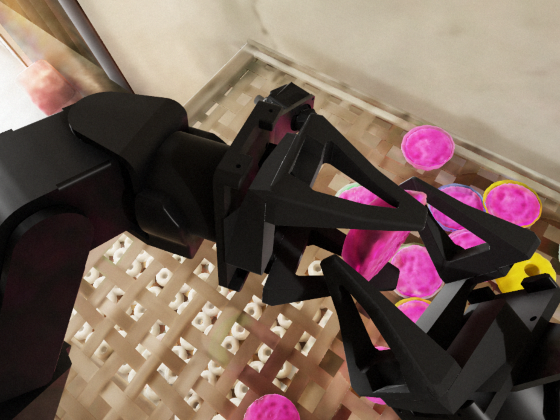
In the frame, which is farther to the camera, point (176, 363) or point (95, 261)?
point (95, 261)

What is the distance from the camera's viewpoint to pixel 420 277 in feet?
1.765

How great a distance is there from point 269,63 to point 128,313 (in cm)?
90.1

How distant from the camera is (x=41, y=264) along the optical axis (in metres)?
0.255

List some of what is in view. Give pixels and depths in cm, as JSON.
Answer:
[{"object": "pink filling", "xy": [432, 153], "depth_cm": 61.6}, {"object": "filled pink container", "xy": [450, 138], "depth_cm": 62.4}, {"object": "filled yellow container", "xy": [488, 189], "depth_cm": 58.1}]

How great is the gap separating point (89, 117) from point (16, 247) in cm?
7.9

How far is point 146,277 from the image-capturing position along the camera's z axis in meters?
0.618

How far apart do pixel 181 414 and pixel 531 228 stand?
18.00 inches

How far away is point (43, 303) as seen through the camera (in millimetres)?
275

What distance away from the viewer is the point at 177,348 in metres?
1.294

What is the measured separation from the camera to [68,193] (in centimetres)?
24.9

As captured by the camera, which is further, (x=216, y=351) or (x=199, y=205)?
(x=216, y=351)

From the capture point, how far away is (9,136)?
0.867ft

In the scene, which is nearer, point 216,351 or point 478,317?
point 478,317

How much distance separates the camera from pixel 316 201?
227mm

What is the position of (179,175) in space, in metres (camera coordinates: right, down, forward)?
(-0.054, -0.019, 0.261)

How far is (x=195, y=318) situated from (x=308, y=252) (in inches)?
31.79

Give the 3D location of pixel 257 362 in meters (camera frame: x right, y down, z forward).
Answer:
(-0.059, 0.392, 1.247)
